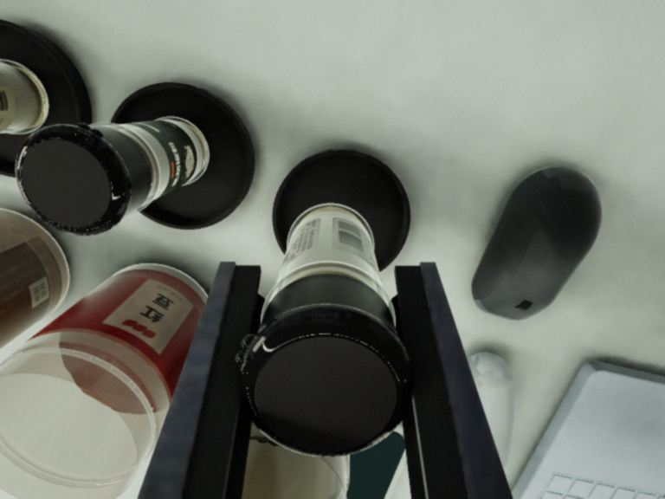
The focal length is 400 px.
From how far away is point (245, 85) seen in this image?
0.238m

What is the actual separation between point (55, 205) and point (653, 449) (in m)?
0.413

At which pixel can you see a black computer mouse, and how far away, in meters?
(542,206), 0.232 meters

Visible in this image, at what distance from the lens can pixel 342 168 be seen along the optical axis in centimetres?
25.1

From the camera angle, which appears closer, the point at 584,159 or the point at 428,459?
the point at 428,459

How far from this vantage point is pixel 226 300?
4.35 inches

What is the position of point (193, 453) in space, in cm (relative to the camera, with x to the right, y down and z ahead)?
(-2.9, 4.2, 8.4)

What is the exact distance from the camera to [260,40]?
0.754 ft

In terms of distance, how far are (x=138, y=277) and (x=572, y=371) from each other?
1.030ft

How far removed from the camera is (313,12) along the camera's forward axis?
225 mm

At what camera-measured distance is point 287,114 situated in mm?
243

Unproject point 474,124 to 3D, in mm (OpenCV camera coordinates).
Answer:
(85, -75, 244)

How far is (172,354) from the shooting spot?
0.718 feet

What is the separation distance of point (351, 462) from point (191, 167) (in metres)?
0.249

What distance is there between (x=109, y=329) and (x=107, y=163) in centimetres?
9.4

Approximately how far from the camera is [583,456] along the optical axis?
12.14 inches

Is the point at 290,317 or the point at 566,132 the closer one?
the point at 290,317

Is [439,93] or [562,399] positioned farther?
[562,399]
